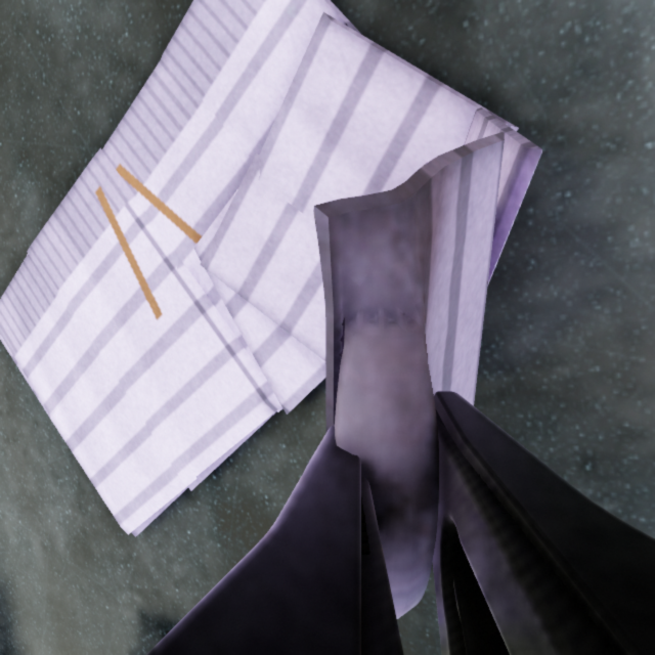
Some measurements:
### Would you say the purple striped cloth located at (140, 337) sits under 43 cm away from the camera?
yep

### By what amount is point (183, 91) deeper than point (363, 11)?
about 4.3 cm

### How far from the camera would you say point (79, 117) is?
about 32.0 cm

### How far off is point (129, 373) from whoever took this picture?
about 31.6 cm

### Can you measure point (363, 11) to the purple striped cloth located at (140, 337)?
about 18.5 cm

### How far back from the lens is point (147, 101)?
about 28.7 cm

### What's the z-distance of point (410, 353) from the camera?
about 7.2 cm

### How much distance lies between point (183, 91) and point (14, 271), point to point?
about 17.5 cm

